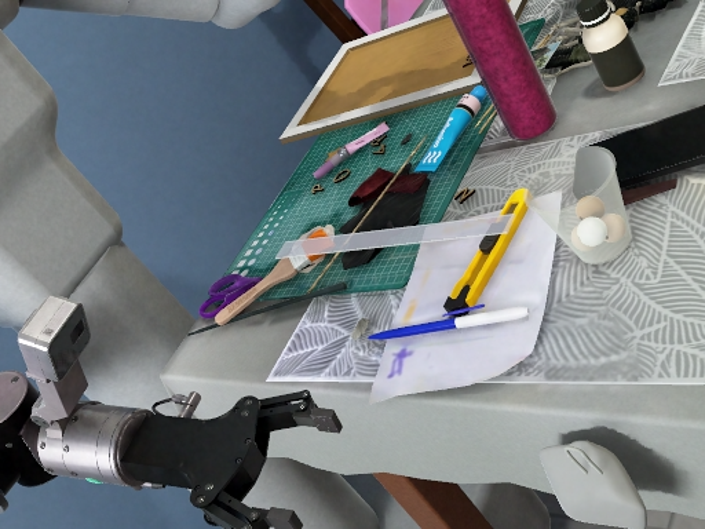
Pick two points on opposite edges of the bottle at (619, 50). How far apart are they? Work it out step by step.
Physical span ≈ 4.3 cm
Edges: (593, 63), (634, 44)
Span in the image = sqrt((634 - 593)^2 + (63 - 44)^2) = 45 px
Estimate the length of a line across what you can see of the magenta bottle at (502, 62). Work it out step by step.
Physical span ≈ 5.4 cm
Edges: (478, 74), (529, 49)
Span in the image = sqrt((529 - 478)^2 + (74 - 49)^2) = 57 px
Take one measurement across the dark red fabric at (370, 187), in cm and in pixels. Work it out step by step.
Physical span ≈ 5.8 cm
Edges: (353, 206), (388, 170)
Span in the image = sqrt((388 - 353)^2 + (206 - 170)^2) = 50 px
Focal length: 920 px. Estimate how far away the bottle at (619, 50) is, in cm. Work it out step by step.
Distance from the camera = focal length * physical span / span in the image = 920 * 4.3 / 45 = 87.9 cm
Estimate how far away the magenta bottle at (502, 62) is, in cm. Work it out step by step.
Distance from the camera = focal length * physical span / span in the image = 920 * 5.4 / 57 = 87.2 cm
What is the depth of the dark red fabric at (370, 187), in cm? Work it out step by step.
Distance from the camera = focal length * physical span / span in the image = 920 * 5.8 / 50 = 106.7 cm
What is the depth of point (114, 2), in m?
1.15
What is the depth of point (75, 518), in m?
1.53
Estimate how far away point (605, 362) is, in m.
0.68
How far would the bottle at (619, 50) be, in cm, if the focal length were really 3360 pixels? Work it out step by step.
Distance from the camera = focal length * physical span / span in the image = 3360 * 4.3 / 45 = 321.1 cm
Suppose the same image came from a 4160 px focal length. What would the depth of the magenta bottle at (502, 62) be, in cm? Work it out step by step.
Distance from the camera = focal length * physical span / span in the image = 4160 * 5.4 / 57 = 394.1 cm
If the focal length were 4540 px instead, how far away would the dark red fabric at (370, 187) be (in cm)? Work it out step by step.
Distance from the camera = focal length * physical span / span in the image = 4540 * 5.8 / 50 = 526.6 cm
